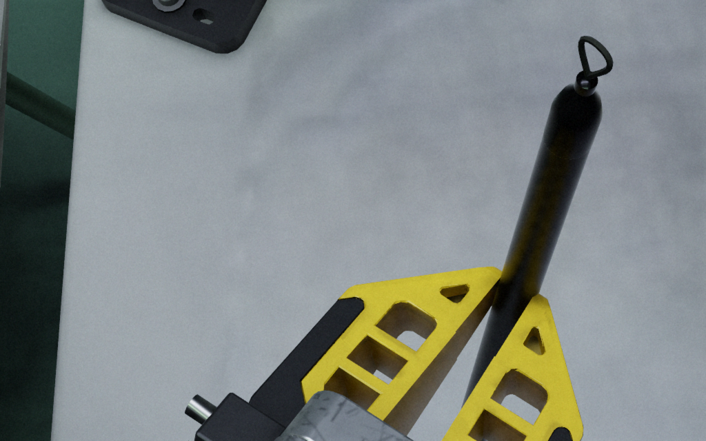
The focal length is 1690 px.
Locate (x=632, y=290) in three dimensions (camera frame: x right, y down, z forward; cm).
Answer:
(10.8, 2.7, 65.3)

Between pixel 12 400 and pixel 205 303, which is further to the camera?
pixel 12 400

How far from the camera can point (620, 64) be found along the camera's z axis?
2.254 ft

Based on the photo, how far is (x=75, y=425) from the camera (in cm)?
66.4

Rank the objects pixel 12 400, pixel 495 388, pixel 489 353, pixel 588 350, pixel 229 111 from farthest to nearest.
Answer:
1. pixel 12 400
2. pixel 229 111
3. pixel 588 350
4. pixel 489 353
5. pixel 495 388

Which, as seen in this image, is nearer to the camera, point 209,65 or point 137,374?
point 137,374

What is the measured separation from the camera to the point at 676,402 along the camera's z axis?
635 mm

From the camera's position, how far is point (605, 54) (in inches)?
11.57

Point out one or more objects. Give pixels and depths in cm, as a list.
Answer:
- plain black calligraphy brush (548, 209): 34.2 cm

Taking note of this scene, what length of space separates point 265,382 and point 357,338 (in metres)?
0.02

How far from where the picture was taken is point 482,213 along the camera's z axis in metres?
0.67

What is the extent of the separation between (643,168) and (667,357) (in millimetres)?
78

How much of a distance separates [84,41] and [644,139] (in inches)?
9.53

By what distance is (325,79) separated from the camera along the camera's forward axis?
0.70 meters

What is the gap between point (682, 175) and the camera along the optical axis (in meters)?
0.67

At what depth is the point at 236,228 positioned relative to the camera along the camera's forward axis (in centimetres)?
68.5

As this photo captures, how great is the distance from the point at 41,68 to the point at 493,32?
37.15 inches

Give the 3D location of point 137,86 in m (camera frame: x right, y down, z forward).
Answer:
(-0.091, -0.057, 0.714)
